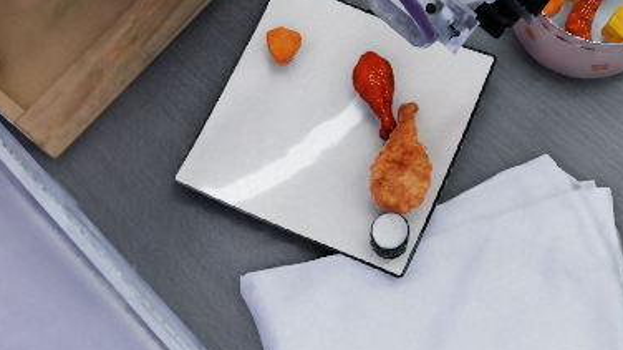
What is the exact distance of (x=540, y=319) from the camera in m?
0.553

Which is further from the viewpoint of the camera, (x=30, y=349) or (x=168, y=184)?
(x=168, y=184)

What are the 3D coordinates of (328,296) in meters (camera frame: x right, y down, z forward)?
(0.015, 0.101, 0.581)

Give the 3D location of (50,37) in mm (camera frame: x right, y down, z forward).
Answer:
(-247, -130, 683)

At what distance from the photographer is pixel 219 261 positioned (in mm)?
616

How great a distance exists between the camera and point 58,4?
692mm

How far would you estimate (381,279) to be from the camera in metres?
0.578

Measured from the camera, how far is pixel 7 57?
0.683m

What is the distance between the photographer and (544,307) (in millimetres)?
556

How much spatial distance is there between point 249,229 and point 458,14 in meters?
0.333

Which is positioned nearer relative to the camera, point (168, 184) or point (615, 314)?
point (615, 314)

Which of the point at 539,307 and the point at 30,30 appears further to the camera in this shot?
the point at 30,30

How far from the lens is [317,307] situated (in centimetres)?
57.8

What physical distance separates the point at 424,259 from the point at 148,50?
0.322 m

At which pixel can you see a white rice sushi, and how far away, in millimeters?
(383, 233), 567 millimeters

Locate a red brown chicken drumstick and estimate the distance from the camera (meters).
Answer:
(375, 78), 0.610 meters

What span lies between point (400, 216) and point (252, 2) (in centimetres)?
26.1

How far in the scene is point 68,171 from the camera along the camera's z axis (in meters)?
0.654

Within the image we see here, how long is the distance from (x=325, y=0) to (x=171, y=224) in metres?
0.247
